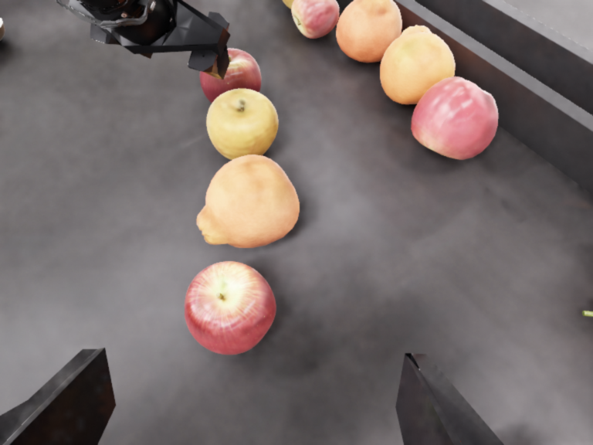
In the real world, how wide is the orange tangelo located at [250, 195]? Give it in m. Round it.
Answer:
~0.09m.
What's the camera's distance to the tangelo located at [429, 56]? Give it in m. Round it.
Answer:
~0.53m.
